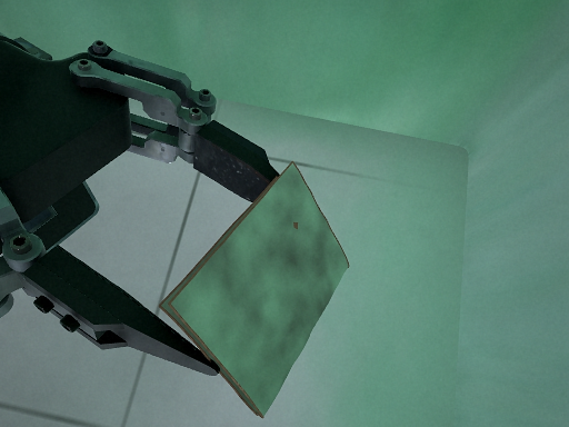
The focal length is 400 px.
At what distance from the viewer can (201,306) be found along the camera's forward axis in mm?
110

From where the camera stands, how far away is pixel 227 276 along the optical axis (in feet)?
0.385

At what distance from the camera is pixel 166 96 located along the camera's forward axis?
0.158m

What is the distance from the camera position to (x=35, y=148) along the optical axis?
0.137 meters

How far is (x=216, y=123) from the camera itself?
0.168 metres

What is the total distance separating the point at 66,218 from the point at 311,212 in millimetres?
133

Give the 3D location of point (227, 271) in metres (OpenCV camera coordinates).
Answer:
(-0.017, 0.017, 0.117)

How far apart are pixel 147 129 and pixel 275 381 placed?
0.419 ft

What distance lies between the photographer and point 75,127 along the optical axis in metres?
0.146

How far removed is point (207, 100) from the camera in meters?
0.172

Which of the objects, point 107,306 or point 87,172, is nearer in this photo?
point 107,306

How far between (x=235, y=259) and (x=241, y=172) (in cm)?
5.2

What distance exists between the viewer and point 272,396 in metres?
0.127

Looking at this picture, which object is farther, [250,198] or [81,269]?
[250,198]

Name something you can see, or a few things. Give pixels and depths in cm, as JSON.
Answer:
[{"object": "folded green sheet", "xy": [295, 258], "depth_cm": 14.1}]

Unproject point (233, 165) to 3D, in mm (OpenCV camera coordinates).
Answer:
(-20, -19, 162)

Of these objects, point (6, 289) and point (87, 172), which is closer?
point (6, 289)
